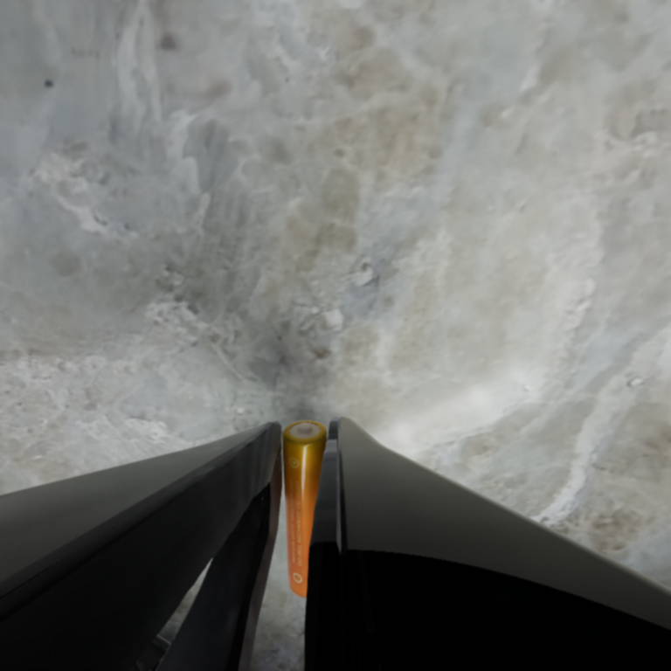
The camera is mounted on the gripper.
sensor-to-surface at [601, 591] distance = 1.2 centimetres
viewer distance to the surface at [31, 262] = 9.2 centimetres
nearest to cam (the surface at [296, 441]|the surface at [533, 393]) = The surface at [296, 441]
